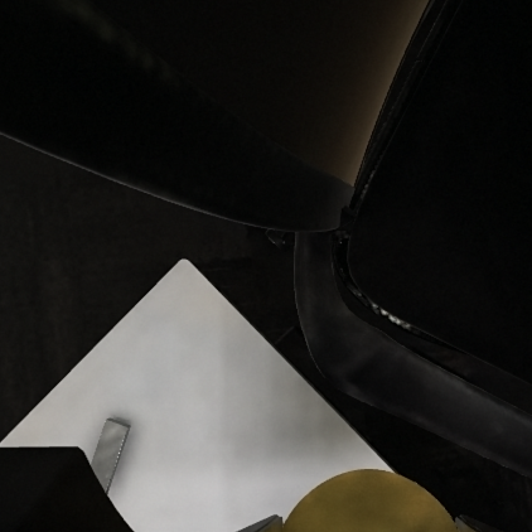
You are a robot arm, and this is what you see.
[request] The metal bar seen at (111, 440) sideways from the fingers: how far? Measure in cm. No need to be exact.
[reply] Roughly 10 cm to the left for the metal bar seen at (111, 440).
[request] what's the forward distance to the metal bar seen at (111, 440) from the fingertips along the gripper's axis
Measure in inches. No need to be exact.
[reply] 2 in in the pointing direction.
